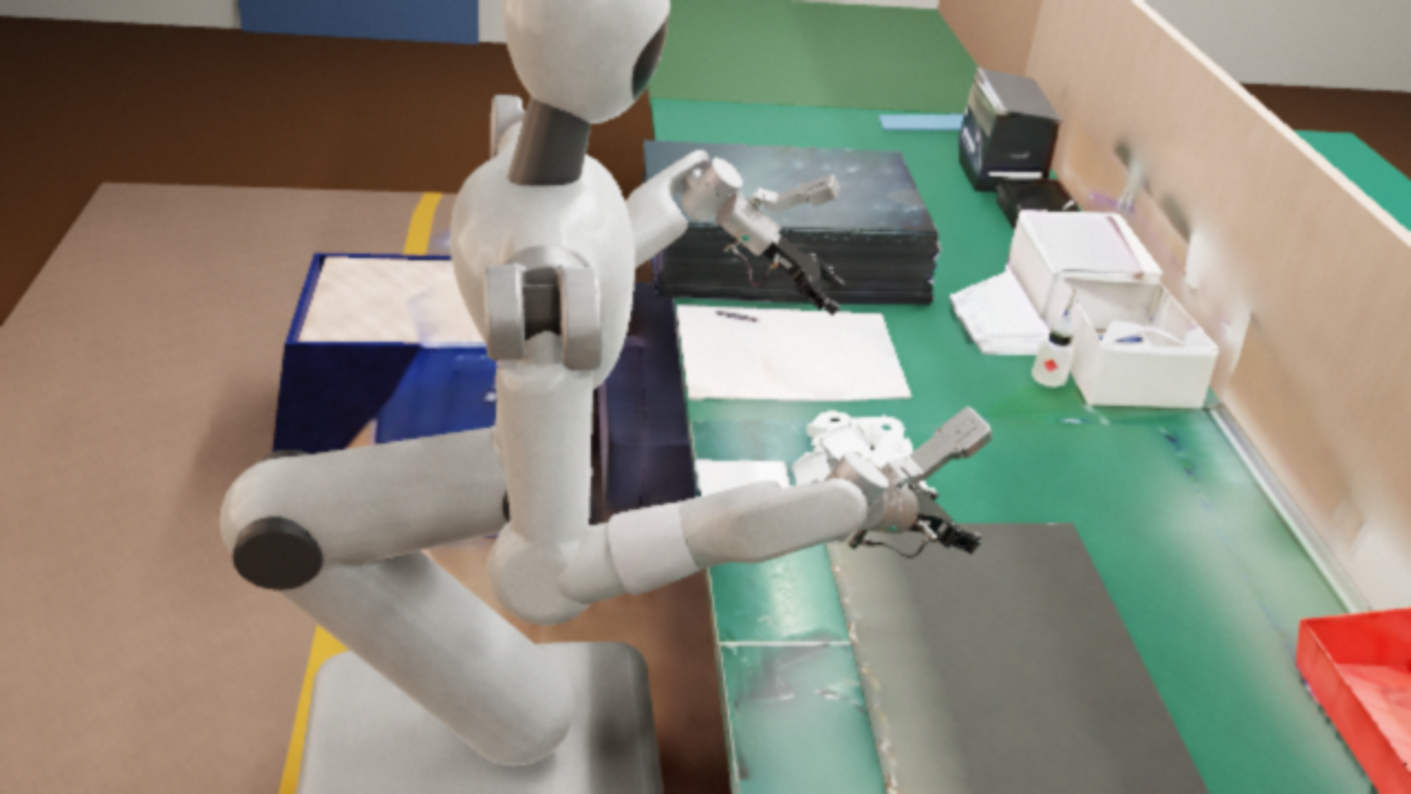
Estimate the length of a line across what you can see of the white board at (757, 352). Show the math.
True size ≈ 37.4 cm
Opposite edges: (683, 352), (894, 352)
Size in the image = 894 − 683 = 211 px
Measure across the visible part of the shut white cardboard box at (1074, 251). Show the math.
True size ≈ 24.0 cm
Opposite edges: (1014, 276), (1130, 229)
Size in the image = √((1130 − 1014)² + (276 − 229)²) = 125 px
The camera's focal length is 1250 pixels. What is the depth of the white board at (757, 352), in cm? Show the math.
Depth = focal length × true size ÷ size in the image = 1250 × 37.4 ÷ 211 = 221.6 cm
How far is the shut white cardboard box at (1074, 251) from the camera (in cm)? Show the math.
Depth = focal length × true size ÷ size in the image = 1250 × 24.0 ÷ 125 = 240.0 cm
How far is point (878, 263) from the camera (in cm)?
229.0
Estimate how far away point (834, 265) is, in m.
2.282
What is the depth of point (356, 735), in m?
1.995
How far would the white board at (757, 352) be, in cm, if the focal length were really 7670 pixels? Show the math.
Depth = focal length × true size ÷ size in the image = 7670 × 37.4 ÷ 211 = 1359.5 cm
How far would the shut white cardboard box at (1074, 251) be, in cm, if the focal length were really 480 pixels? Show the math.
Depth = focal length × true size ÷ size in the image = 480 × 24.0 ÷ 125 = 92.2 cm
